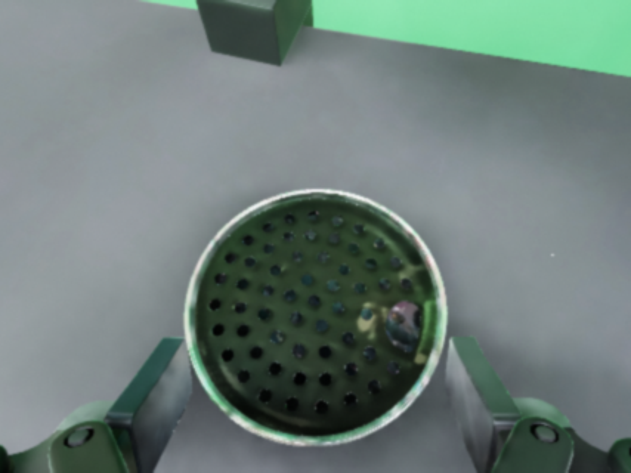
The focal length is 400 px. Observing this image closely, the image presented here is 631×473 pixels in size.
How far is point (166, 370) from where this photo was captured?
11.3 cm

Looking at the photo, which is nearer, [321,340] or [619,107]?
[321,340]

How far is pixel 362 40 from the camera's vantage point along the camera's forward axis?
24.7cm

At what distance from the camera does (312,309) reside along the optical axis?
13.7 centimetres

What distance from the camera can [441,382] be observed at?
0.514ft

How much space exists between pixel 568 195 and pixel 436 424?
12.9 cm

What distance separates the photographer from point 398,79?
23.1 cm

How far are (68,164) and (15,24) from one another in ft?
0.42

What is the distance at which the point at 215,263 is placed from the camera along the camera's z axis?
0.477 feet

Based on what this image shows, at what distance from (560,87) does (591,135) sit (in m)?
0.04

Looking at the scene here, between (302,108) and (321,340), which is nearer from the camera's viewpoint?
(321,340)

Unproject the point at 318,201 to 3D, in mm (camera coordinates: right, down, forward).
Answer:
(1, -14, 156)

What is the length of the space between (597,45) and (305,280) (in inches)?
12.97

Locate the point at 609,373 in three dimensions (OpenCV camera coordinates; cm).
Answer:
(11.9, 5.5, 15.6)

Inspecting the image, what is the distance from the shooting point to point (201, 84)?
23.3 cm

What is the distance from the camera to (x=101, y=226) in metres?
0.19

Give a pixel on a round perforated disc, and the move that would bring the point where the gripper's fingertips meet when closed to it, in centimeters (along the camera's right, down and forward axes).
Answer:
(333,299), offset (0.5, -1.6, -0.5)
